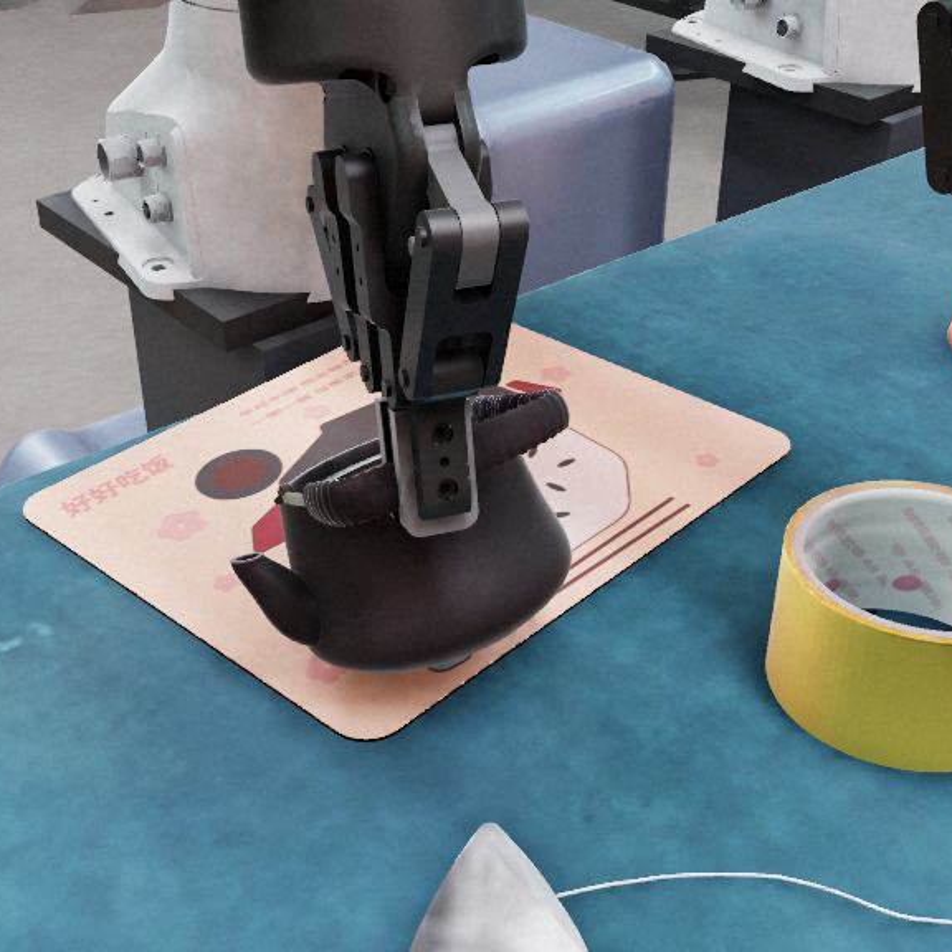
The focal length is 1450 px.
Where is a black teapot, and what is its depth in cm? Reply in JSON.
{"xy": [458, 605], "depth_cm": 44.6}
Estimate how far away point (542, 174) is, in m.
0.953
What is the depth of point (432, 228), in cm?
33.3
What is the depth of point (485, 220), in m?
0.337
